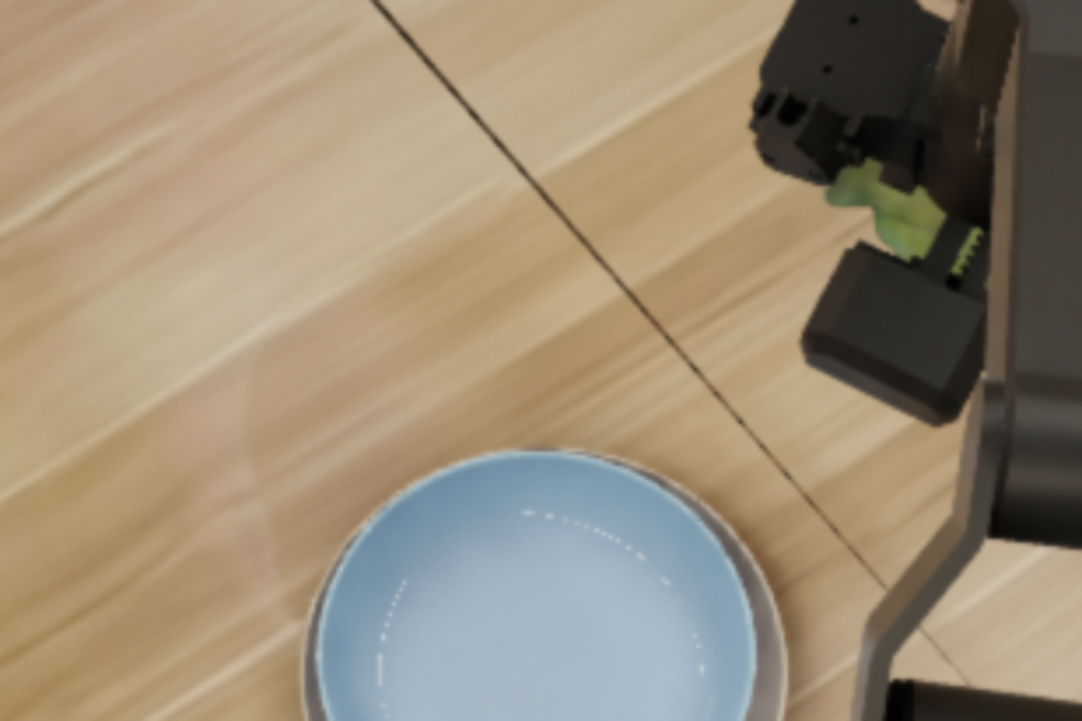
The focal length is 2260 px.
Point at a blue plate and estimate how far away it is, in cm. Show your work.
Location: (530, 701)
Endpoints: (315, 656), (755, 656)
Size in the image = 755 - 315 = 440 px
Actual size ≈ 19.5 cm
Distance = focal length × actual size / size in the image = 2260 × 19.5 / 440 = 100.2 cm
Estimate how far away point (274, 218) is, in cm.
113.3
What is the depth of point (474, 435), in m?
1.081
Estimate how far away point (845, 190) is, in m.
0.876
